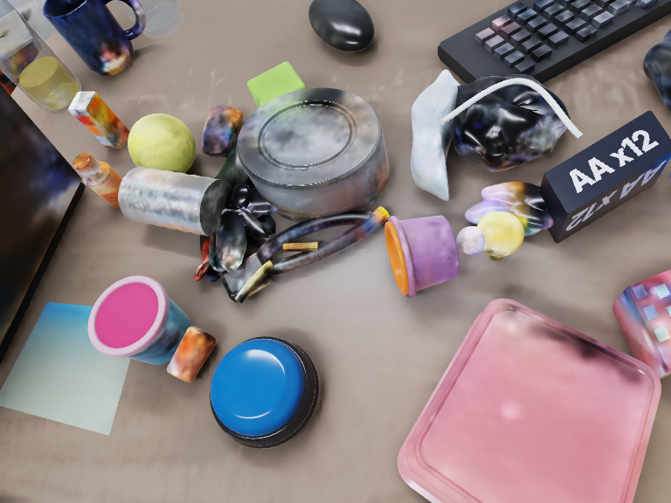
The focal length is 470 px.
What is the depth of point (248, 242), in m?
0.466
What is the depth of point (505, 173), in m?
0.438
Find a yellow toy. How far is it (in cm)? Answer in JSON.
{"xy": [505, 230], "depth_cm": 36.2}
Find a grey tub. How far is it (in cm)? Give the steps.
Pixel: (308, 146)
Edges: (242, 166), (384, 140)
Size in pixels = √((384 - 242)² + (166 - 140)²) = 144 px
Physical size ≈ 12.9 cm
Distance from the camera = focal length · physical size / size in pixels = 470 · 12.9 / 144 = 42.1 cm
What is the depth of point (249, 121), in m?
0.451
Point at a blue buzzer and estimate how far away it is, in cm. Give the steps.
Pixel: (268, 385)
Edges: (265, 336), (265, 448)
Size in pixels = 448 - 336 = 112 px
Physical size ≈ 8.2 cm
Distance from the camera = focal length · physical size / size in pixels = 470 · 8.2 / 112 = 34.4 cm
